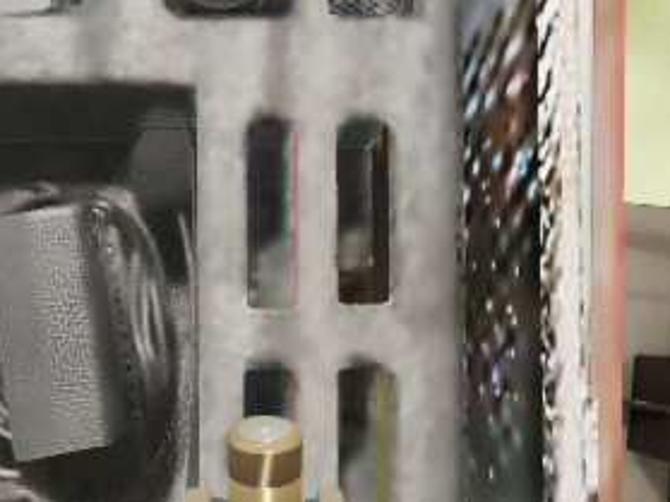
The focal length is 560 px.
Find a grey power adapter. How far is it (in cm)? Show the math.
Pixel: (58, 294)
Opposite edges: (37, 209), (72, 451)
Size in the image = √((72 − 37)² + (451 − 209)²) = 245 px
True size ≈ 7.0 cm
Depth = focal length × true size / size in the image = 560 × 7.0 / 245 = 16.0 cm
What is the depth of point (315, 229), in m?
0.163
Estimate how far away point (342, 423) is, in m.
0.182
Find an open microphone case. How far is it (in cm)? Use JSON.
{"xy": [531, 58], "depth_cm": 12.4}
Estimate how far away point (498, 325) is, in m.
0.142
